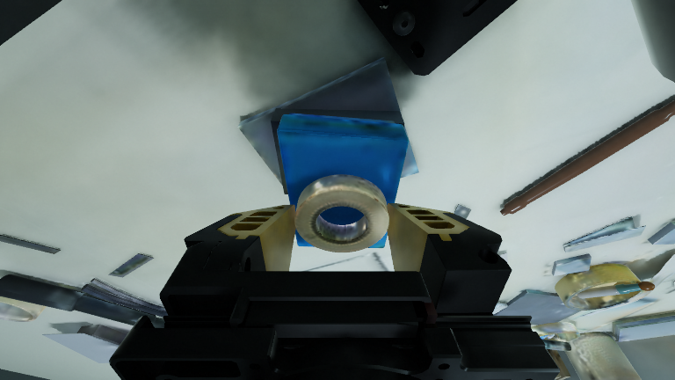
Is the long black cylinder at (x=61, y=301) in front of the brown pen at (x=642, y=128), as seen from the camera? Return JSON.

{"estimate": false}

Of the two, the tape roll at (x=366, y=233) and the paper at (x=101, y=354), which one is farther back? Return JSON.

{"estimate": "paper"}

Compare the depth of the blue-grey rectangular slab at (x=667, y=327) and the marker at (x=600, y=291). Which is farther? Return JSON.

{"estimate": "blue-grey rectangular slab"}

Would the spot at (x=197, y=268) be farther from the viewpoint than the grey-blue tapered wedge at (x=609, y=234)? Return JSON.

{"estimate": false}

